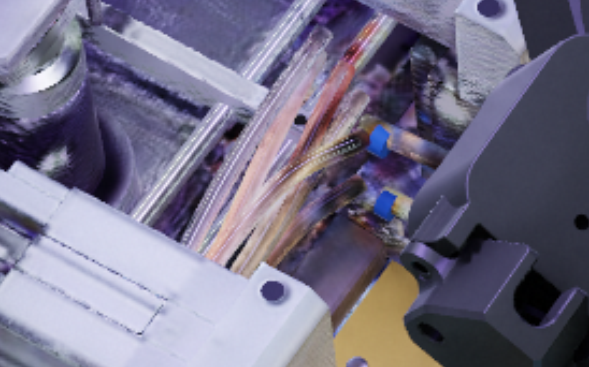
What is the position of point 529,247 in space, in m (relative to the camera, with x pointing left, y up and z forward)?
(-0.044, -0.012, 0.886)

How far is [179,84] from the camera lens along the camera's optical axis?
58.19 inches

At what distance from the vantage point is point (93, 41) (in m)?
1.49

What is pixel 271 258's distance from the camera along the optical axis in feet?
4.69

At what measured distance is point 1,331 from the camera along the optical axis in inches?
51.53

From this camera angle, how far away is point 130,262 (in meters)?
1.31

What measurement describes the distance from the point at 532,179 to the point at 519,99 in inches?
0.61

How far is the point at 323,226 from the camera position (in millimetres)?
1493

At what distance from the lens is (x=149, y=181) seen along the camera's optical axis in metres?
1.51

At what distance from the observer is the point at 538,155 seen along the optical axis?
0.90 meters

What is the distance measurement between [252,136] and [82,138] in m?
0.07

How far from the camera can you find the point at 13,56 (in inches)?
53.51

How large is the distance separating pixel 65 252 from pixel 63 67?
0.11 m

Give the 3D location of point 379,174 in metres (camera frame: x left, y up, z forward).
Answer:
(-0.026, 0.003, 1.471)

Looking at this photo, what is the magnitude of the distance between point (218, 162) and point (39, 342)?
0.22 metres

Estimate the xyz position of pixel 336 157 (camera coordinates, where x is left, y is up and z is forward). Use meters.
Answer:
(-0.012, 0.008, 1.408)
